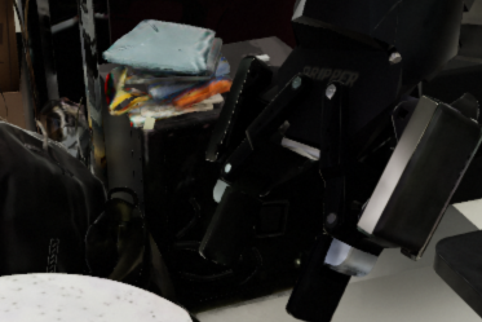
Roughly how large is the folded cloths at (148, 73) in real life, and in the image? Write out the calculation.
Actual size ≈ 22.5 cm
Opposite edges: (104, 87), (219, 52)
Apparent size = √((219 − 104)² + (87 − 52)²) = 120 px
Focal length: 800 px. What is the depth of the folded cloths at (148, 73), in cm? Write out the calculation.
Depth = focal length × actual size ÷ apparent size = 800 × 22.5 ÷ 120 = 150.0 cm
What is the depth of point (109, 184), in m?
1.76
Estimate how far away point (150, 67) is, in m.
1.41
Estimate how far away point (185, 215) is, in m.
1.59
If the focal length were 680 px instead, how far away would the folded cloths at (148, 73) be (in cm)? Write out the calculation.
Depth = focal length × actual size ÷ apparent size = 680 × 22.5 ÷ 120 = 127.5 cm
